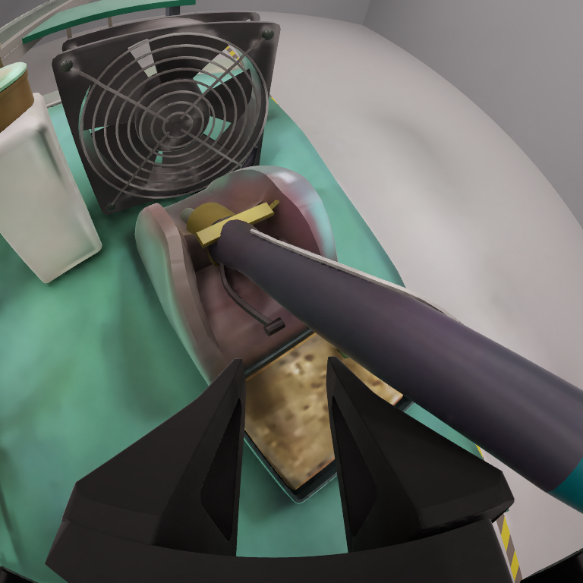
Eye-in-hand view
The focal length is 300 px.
farther target (the white bottle at [29, 221], the soldering iron at [523, 403]) = The white bottle.
more distant of the surface at [55, 514] / the surface at [358, 429] = The surface at [55, 514].
the surface at [74, 482] → the surface at [200, 422] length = 130mm.
deeper of the dark grey fan at [148, 111] and the surface at [313, 468] = The dark grey fan at [148, 111].
